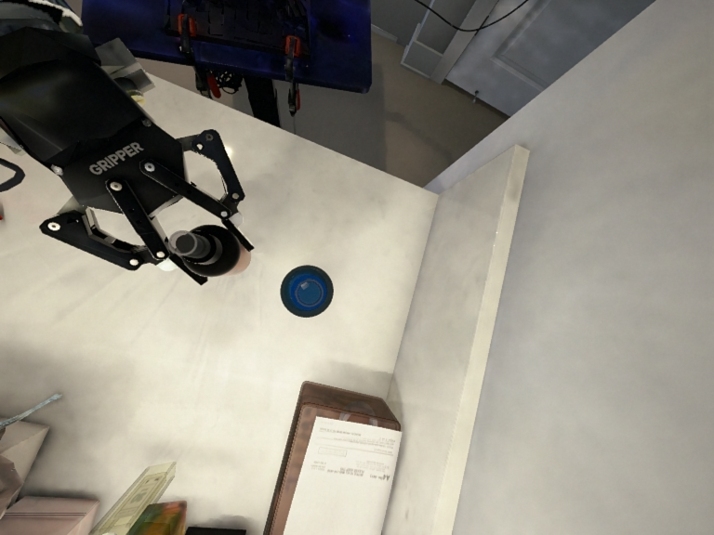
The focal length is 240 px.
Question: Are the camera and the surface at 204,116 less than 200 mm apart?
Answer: No.

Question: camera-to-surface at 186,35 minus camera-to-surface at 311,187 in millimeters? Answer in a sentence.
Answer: The surface at 186,35 is farther by 108 mm.

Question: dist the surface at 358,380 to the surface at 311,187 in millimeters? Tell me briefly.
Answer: Somewhere around 300 mm.

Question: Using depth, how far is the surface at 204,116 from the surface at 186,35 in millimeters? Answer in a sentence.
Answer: The distance is about 305 mm.

